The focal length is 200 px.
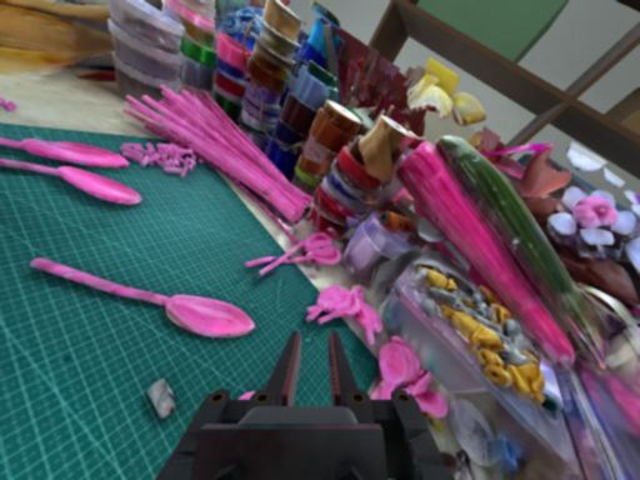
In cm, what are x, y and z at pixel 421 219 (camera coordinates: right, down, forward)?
(15.2, -3.1, 30.4)

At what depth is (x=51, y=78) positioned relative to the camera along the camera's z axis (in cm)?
29.9

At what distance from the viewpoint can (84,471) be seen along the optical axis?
0.354 ft

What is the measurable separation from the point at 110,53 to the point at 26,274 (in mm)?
408

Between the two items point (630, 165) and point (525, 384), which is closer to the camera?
point (525, 384)

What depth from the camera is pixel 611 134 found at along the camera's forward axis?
0.773m

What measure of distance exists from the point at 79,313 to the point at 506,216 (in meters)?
0.424

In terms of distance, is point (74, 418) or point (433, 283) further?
point (433, 283)

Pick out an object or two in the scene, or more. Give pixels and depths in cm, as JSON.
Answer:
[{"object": "packed green pipe cleaners", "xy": [476, 180], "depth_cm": 26.4}, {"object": "gold twisted decoration", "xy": [466, 329], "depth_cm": 21.9}, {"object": "long pink petal", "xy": [206, 323], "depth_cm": 17.7}, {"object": "clear box", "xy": [414, 326], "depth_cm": 26.4}]

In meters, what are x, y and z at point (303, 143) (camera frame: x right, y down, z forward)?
(-0.031, -0.180, 0.379)

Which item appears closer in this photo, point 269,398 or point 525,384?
point 269,398

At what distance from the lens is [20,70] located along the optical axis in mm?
274

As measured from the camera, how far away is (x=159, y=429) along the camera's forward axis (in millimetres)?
129

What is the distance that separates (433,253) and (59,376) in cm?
38.2

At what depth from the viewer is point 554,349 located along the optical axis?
0.750ft

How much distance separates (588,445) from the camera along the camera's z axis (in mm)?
177

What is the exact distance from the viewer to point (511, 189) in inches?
10.22

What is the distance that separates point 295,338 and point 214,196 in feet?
0.774
